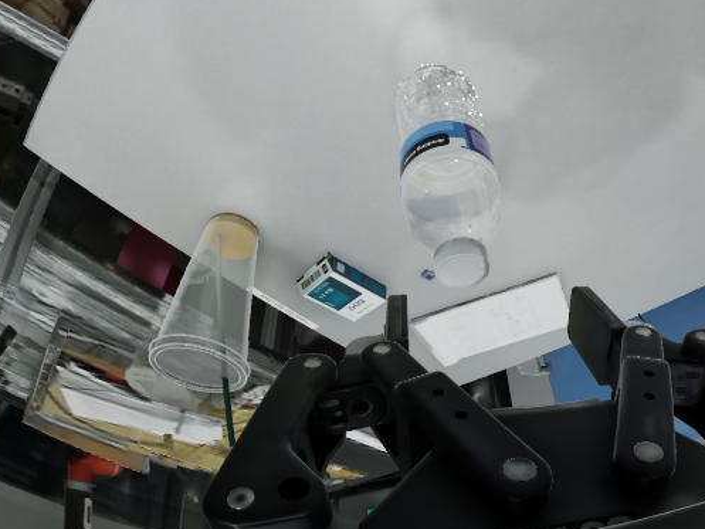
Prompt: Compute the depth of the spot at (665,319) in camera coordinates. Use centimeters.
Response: 77.0 centimeters.

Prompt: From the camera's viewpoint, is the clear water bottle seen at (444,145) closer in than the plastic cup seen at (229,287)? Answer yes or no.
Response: Yes.

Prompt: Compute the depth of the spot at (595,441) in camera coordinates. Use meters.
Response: 0.077 meters.

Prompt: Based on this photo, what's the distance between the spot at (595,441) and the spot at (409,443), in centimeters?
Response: 4.2 centimeters.

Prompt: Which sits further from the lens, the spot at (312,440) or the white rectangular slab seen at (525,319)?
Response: The white rectangular slab seen at (525,319).

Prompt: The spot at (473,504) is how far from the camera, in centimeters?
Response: 6.8 centimeters.

